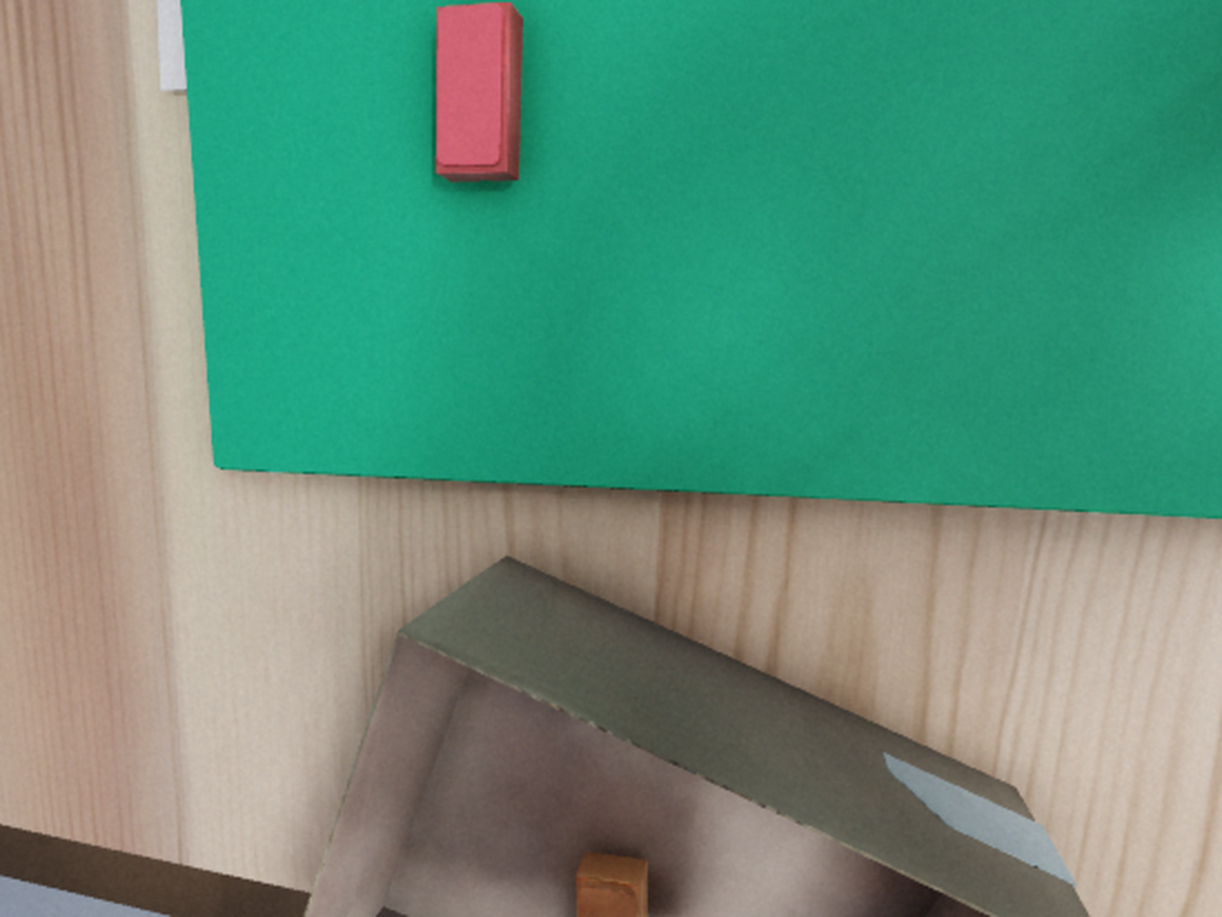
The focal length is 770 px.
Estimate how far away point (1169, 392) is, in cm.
14.2
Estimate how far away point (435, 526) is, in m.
0.193
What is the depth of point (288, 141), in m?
0.175
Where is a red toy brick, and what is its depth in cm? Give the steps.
Pixel: (466, 56)
Endpoints: (436, 92), (520, 92)
Apparent size = 520 − 436 = 84 px
True size ≈ 1.7 cm
Distance = focal length × true size ÷ apparent size = 770 × 1.7 ÷ 84 = 15.6 cm
